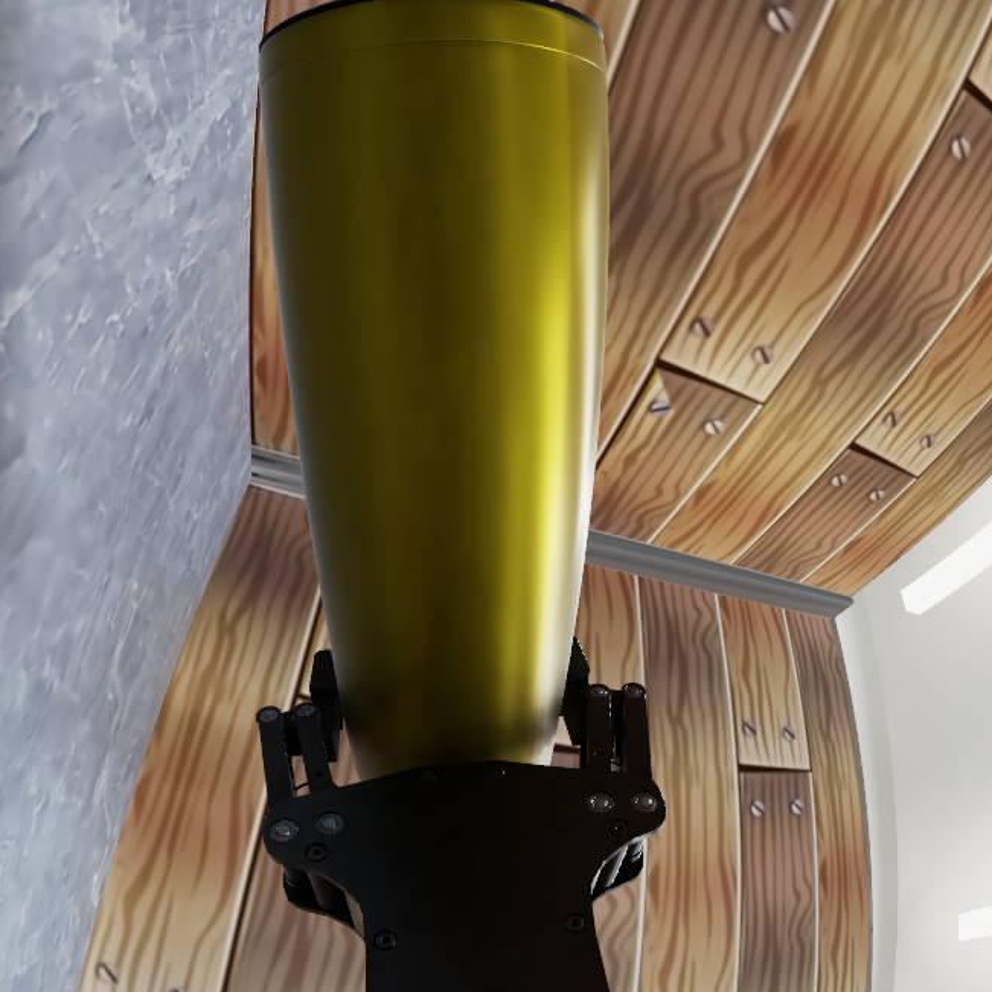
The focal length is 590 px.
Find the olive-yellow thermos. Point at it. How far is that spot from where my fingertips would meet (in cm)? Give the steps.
Where the fingertips would meet: pixel (447, 671), depth: about 17.9 cm
Olive-yellow thermos: pixel (453, 284), depth: about 8.2 cm
Forward = object depth - fingertip depth = 8.2 - 17.9 = -9.7 cm
Right of the fingertips: about -0.5 cm
Down from the fingertips: about -8.3 cm
Total distance = sqrt(forward^2 + right^2 + down^2) = sqrt((-9.7)^2 + (-0.5)^2 + (-8.3)^2) = 12.8 cm
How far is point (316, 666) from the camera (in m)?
0.170
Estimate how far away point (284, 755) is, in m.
0.138
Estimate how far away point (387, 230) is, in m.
0.080
